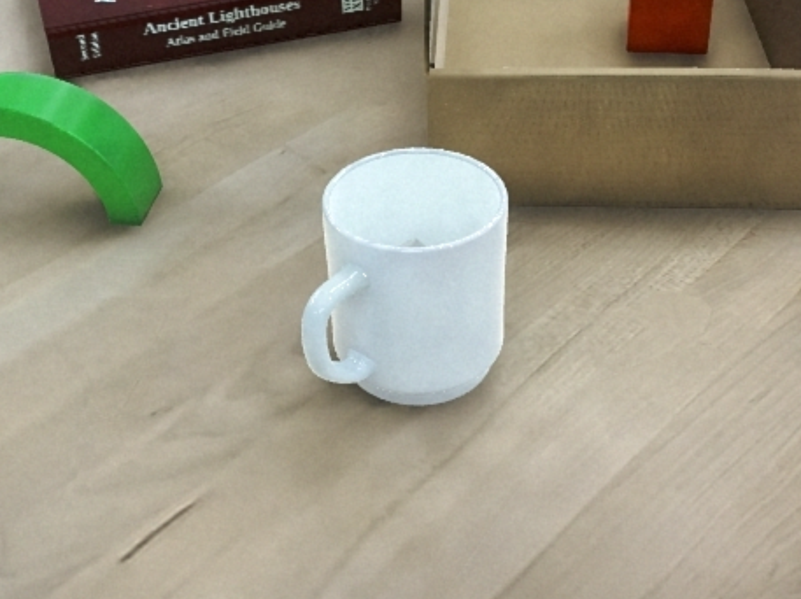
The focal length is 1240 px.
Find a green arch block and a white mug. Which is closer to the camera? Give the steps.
Green arch block: at (58, 126), depth ≈ 64.9 cm
White mug: at (426, 354), depth ≈ 52.2 cm
Comparison: 52.2 < 64.9
Closer: white mug
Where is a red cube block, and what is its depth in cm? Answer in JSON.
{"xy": [670, 20], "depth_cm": 78.7}
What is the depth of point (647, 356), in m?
0.566
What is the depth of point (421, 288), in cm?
50.1
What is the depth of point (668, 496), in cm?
49.5
